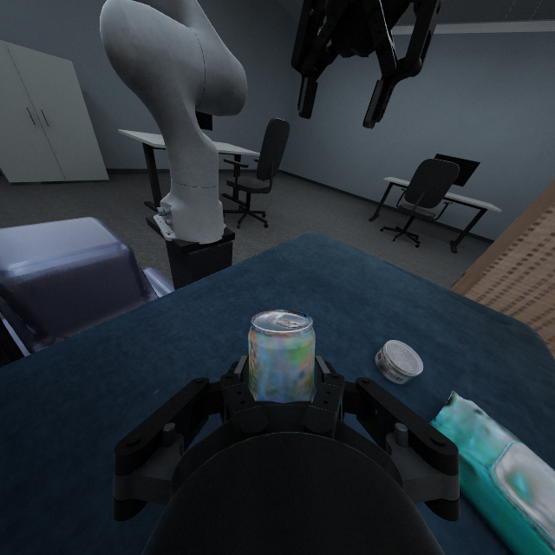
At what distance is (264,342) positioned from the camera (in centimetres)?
13.6

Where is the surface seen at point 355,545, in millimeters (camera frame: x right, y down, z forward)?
(12, 41, 29)

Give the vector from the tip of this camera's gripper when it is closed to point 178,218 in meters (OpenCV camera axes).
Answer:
(-0.250, -0.229, 0.300)

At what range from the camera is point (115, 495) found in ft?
0.234

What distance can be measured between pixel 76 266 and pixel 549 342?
120.0 cm

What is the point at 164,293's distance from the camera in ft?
2.694

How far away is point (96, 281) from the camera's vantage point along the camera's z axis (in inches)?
16.11

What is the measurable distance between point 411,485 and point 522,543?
27.3cm

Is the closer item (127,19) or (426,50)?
(426,50)

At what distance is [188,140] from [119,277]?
13.28 inches

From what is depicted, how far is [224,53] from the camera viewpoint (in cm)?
36.0

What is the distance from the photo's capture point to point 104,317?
45.9cm

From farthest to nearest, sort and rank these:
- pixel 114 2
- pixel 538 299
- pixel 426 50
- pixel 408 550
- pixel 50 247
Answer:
pixel 538 299, pixel 50 247, pixel 114 2, pixel 426 50, pixel 408 550

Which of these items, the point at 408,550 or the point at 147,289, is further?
the point at 147,289

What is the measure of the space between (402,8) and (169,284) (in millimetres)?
954

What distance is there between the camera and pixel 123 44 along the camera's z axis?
0.889ft

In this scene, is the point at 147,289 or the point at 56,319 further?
the point at 147,289

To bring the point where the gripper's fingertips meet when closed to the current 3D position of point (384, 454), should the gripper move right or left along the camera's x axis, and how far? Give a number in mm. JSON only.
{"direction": "right", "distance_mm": 38}

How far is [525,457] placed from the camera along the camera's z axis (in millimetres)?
208

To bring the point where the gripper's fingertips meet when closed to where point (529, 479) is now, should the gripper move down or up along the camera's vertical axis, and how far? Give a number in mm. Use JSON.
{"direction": "down", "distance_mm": 125}

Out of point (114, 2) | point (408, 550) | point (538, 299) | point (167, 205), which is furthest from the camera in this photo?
point (538, 299)

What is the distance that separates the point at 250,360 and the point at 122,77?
474 mm

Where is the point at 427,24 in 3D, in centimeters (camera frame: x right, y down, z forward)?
(12.8, -21.7, 16.3)

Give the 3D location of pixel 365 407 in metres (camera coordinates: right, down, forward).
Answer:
(0.055, 0.081, 0.119)

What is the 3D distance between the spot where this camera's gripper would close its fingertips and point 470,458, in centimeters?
24.4

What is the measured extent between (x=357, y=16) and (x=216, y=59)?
11.22 inches

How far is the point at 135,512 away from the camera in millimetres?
73
